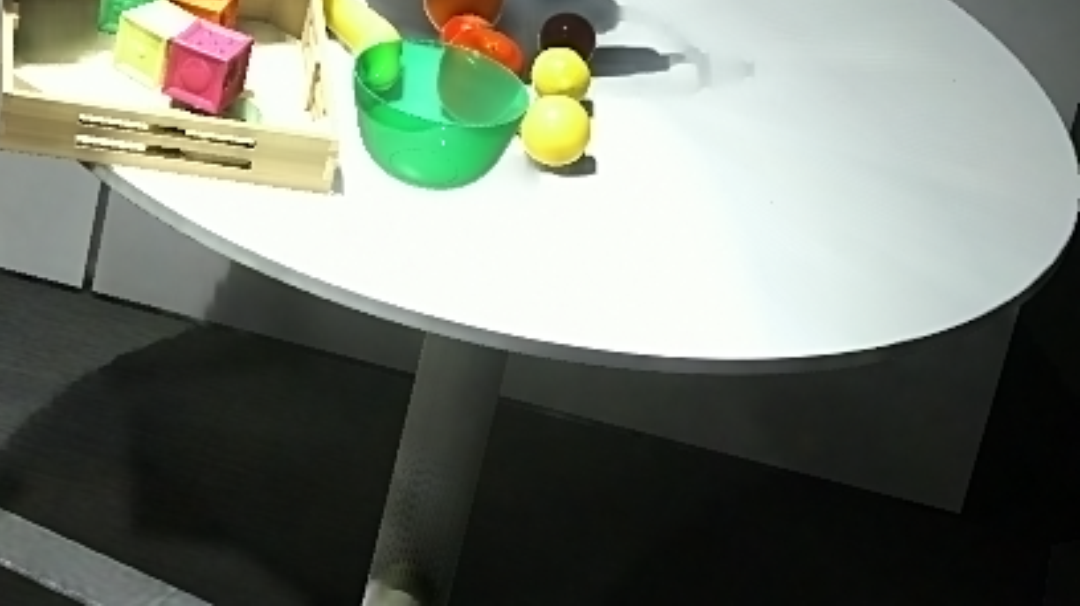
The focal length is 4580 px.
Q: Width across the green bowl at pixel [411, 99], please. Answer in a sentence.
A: Edge to edge, the green bowl at pixel [411, 99] spans about 0.14 metres.
